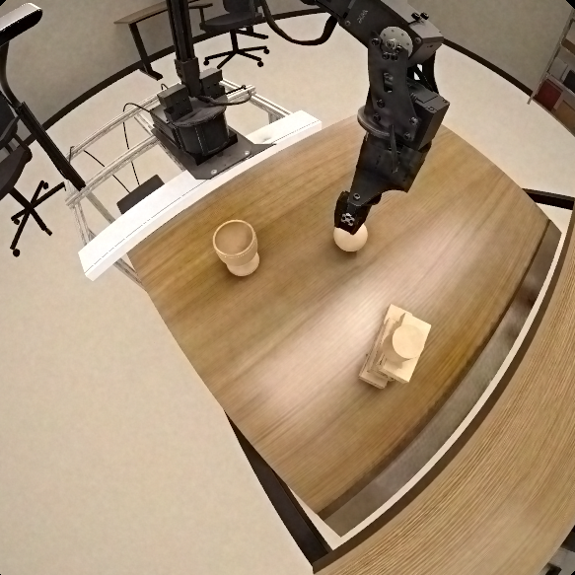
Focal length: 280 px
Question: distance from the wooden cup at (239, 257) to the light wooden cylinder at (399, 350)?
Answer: 180 mm

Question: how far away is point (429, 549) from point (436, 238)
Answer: 359 mm

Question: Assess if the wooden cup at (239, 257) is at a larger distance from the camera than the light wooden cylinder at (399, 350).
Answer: yes

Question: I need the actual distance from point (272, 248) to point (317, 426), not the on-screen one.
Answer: 218 mm

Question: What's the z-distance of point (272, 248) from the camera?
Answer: 347 mm

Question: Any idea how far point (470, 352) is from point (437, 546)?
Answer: 236 mm

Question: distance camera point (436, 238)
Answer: 346 mm

